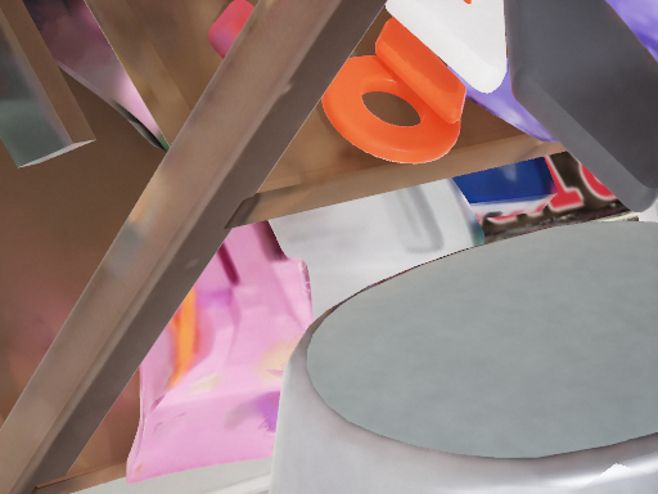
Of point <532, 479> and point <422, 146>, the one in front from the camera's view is point <532, 479>.
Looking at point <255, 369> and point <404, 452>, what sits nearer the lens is point <404, 452>.
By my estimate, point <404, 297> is 381 mm from the camera.
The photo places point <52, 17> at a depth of 939 mm.
